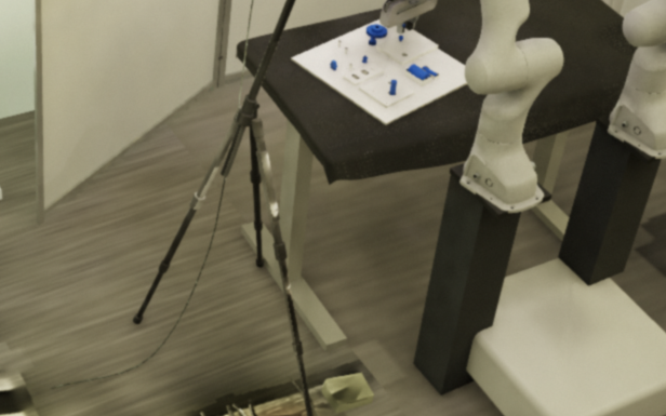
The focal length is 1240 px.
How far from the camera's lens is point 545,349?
347.7 cm

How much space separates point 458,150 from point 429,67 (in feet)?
1.061

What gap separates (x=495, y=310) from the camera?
348.5 centimetres

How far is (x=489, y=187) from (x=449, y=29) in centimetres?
77.7

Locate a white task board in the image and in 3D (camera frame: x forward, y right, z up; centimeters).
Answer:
(357, 88), at (343.8, 6.7, 33.1)

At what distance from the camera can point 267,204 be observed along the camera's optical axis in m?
3.200

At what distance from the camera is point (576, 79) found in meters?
3.582

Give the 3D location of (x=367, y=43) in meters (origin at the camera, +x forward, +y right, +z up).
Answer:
(3.613, 0.099, 0.477)

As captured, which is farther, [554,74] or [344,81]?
[344,81]

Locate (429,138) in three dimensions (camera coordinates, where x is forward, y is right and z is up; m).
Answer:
(3.306, 0.256, 0.183)

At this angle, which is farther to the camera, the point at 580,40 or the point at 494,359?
the point at 580,40

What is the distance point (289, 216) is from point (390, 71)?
539 mm

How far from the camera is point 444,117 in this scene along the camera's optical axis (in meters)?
3.382

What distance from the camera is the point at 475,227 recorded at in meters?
3.201

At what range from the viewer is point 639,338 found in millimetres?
3544

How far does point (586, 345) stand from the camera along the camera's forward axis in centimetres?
350.5

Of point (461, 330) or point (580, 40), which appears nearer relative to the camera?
point (461, 330)

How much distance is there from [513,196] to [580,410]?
64.9 cm
